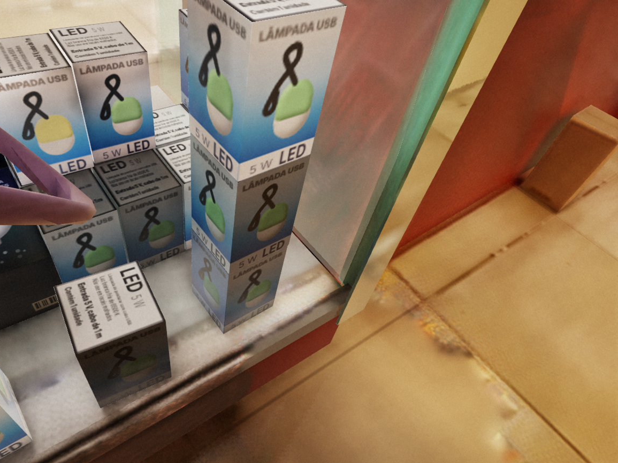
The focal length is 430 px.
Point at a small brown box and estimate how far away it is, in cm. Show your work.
Location: (563, 167)
Edge pixels: (553, 141), (596, 173)
Span in the image = √((596 − 553)² + (173 − 141)²) = 54 px
Physical span ≈ 8.9 cm
Distance from the camera = focal length × physical span ÷ span in the image = 430 × 8.9 ÷ 54 = 70.9 cm
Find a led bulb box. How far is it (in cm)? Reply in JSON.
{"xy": [45, 92], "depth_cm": 32.3}
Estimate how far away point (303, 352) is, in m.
0.488
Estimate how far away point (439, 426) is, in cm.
48.3
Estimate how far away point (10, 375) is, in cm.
35.9
